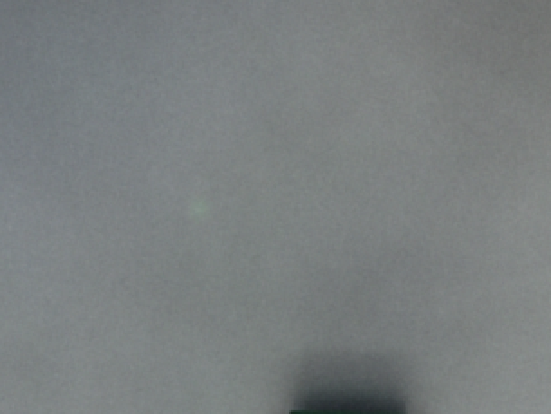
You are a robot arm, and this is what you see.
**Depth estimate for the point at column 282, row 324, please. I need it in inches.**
7.1

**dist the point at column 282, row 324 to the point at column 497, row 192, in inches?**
2.5

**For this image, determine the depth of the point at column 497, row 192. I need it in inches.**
6.9

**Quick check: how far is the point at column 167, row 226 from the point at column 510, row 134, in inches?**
3.4

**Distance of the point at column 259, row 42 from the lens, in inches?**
6.7

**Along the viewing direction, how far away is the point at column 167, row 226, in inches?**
7.0

